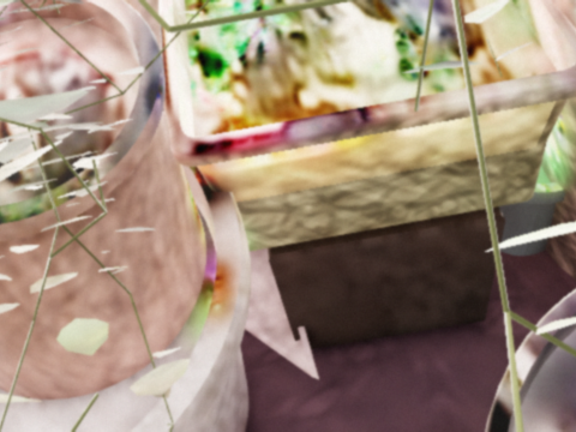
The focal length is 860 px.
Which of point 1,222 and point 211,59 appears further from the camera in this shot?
point 211,59

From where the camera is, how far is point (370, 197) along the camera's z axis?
496 mm

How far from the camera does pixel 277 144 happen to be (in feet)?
1.364

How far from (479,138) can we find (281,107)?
346 mm

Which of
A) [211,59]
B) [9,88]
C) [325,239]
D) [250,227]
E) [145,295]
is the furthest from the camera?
[325,239]

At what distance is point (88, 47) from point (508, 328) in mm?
341

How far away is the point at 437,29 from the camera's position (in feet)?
1.483

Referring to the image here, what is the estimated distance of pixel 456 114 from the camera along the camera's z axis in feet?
1.362

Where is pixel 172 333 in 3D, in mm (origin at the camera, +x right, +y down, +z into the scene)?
(-62, 63, 459)

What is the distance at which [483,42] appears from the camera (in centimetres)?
44.5

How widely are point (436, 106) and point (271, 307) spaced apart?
314 mm

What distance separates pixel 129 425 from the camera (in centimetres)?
44.4

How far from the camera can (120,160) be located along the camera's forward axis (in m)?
0.356

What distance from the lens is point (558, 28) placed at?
42.1 cm

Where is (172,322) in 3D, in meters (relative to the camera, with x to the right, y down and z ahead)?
(-0.062, 0.057, 0.454)

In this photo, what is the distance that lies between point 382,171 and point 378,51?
6.6cm

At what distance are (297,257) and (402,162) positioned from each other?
10.9 cm

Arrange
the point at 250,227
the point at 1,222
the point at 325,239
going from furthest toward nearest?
1. the point at 325,239
2. the point at 250,227
3. the point at 1,222

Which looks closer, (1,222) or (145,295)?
(1,222)

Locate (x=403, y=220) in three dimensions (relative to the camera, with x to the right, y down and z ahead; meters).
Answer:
(0.071, 0.003, 0.526)

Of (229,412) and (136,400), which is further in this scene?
(229,412)

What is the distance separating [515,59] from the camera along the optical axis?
43.9 centimetres

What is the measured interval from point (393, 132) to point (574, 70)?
0.090m
